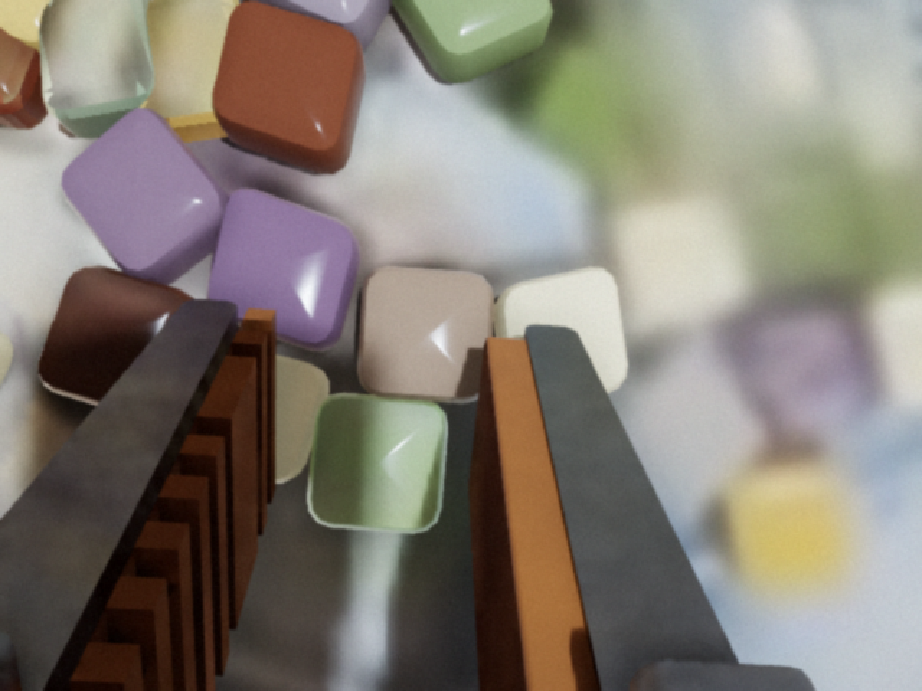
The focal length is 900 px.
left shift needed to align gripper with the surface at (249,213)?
yes
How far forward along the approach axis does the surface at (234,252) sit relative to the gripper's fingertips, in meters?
0.009 meters
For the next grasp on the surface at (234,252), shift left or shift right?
left
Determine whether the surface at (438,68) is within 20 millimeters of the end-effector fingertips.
no
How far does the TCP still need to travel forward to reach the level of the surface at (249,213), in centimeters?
1.1 centimeters
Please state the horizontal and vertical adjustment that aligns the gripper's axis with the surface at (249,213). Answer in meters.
left by 0.011 meters; up by 0.013 meters
